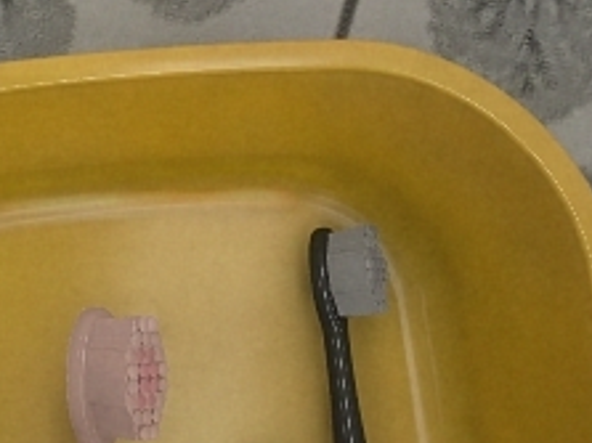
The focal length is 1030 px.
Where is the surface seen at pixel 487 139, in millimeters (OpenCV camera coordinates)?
(34, -15, 201)

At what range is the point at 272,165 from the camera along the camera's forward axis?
9.69 inches

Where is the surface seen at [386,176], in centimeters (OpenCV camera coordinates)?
(1.9, -1.0, 24.2)

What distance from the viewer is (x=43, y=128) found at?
0.668ft

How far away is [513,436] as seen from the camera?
0.741ft

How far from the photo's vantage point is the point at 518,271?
0.217 meters

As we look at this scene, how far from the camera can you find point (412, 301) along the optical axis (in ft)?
0.827

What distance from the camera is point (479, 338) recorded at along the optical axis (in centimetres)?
23.8

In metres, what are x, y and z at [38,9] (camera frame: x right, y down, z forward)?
(-0.064, -0.054, 0.250)

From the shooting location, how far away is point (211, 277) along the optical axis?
245 mm

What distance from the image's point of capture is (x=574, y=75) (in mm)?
272

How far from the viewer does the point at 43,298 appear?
0.778ft
